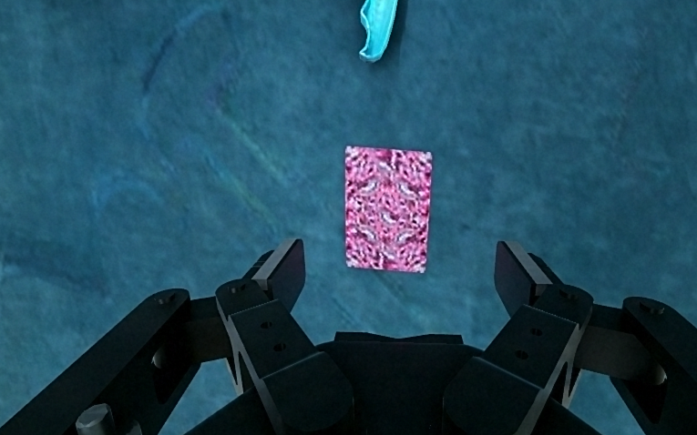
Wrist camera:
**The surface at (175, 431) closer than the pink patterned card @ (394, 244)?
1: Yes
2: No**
2

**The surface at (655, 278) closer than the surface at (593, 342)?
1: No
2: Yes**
1

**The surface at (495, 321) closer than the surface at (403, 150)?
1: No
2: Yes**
1

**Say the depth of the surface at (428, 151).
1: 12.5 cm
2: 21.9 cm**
2

